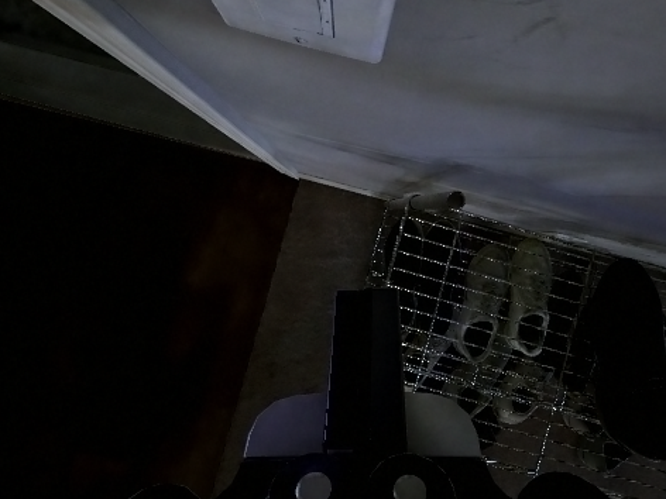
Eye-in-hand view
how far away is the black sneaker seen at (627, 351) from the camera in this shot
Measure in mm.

The depth of the black sneaker seen at (627, 351) is 788 millimetres.

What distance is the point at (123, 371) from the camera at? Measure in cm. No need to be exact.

From the viewpoint of this photo, the point at (123, 371) is 149 centimetres away.

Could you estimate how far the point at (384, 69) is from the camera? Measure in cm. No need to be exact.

Relative to the camera, the point at (384, 69) sits at a depth of 26 centimetres.

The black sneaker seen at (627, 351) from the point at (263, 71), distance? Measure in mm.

Between the black sneaker seen at (627, 351) and the point at (263, 71), the distance is 741 millimetres.

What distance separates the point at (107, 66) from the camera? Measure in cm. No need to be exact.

The distance from the camera to the point at (107, 66) is 147 centimetres.

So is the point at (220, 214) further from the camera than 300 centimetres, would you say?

Nope.

